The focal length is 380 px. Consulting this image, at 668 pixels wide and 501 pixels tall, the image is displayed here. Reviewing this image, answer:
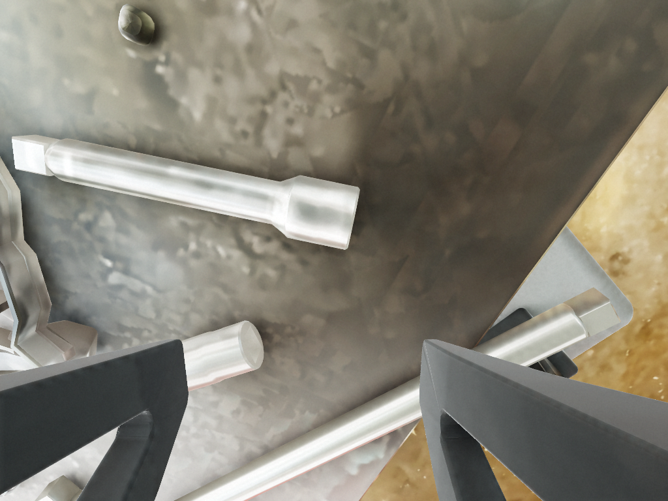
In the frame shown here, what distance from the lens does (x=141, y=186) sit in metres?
0.140

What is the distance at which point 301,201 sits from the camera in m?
0.134

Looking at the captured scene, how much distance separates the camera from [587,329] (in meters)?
0.155

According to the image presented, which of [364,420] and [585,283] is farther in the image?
[585,283]

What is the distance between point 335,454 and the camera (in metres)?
0.184

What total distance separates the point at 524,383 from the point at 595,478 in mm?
11

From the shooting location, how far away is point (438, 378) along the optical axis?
0.064m

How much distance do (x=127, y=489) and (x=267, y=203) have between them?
9.7 cm

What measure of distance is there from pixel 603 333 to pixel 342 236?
83.8 centimetres

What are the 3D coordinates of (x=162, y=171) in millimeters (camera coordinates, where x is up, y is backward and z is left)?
(29, -139, 63)

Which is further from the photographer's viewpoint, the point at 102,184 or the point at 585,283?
the point at 585,283

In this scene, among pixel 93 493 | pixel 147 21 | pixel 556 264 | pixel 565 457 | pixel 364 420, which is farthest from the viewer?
pixel 556 264

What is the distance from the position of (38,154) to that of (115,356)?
0.127 meters

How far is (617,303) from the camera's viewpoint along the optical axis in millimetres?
737

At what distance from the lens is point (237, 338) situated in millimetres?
161

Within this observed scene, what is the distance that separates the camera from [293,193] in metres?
0.134

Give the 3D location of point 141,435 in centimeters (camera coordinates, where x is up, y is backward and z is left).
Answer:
(-3.1, -6.3, 3.2)
